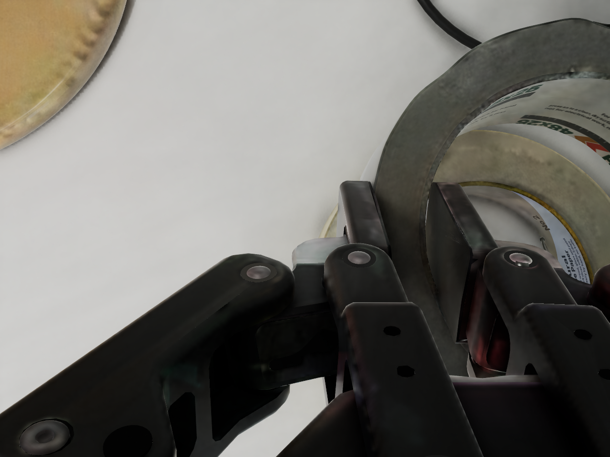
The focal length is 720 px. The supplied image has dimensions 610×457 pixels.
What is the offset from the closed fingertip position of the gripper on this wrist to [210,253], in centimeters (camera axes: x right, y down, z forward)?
(-5.6, 1.1, 8.6)

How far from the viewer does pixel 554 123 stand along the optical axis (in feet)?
0.70

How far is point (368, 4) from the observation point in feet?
0.90

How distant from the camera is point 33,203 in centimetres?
25.7

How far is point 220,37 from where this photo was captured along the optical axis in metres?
0.27

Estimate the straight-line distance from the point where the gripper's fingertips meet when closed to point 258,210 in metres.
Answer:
0.10

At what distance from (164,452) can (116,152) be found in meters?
0.19

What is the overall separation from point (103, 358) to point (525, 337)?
2.42 inches

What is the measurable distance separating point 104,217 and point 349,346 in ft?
0.58

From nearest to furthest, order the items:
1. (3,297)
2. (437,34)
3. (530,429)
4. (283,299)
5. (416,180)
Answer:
(530,429)
(283,299)
(416,180)
(3,297)
(437,34)

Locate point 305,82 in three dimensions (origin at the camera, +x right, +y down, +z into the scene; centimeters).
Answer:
(0.0, -5.4, 26.9)

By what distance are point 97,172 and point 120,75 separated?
3.6 centimetres

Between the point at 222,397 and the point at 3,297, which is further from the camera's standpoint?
the point at 3,297

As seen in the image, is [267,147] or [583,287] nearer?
[583,287]

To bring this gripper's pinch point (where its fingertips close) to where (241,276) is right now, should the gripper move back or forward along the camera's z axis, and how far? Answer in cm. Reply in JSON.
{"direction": "back", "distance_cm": 5.4}

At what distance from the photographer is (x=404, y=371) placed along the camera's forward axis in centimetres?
9.3

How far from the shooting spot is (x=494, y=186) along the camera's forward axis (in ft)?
0.82

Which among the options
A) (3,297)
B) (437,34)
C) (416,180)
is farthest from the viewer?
(437,34)

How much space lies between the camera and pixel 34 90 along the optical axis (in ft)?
0.81

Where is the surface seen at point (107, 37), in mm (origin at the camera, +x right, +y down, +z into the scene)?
(-70, -68, 256)

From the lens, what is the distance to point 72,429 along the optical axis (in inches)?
3.47

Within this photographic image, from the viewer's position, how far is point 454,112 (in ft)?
0.55

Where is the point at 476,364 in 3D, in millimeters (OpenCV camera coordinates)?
(33, 26, 139)

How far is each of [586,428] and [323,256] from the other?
6.5cm

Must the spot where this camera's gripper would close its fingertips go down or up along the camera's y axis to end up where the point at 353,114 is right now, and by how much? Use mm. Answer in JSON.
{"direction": "up", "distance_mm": 41}

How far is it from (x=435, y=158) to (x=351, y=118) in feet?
0.35

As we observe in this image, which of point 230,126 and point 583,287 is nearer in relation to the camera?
point 583,287
